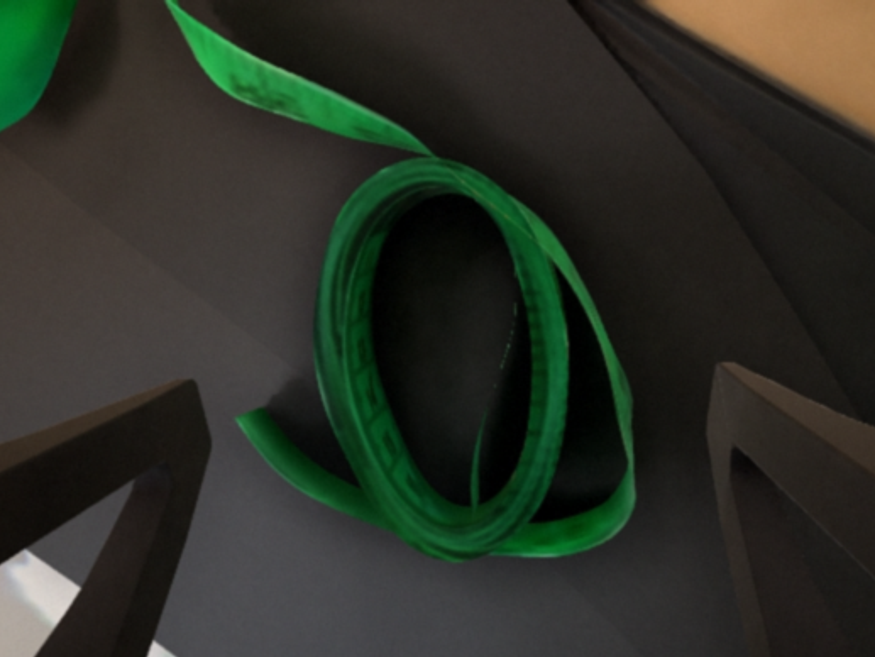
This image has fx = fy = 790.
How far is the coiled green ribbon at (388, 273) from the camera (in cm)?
15.5
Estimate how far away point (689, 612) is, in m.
0.172
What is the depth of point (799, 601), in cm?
10.6
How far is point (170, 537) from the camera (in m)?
0.119
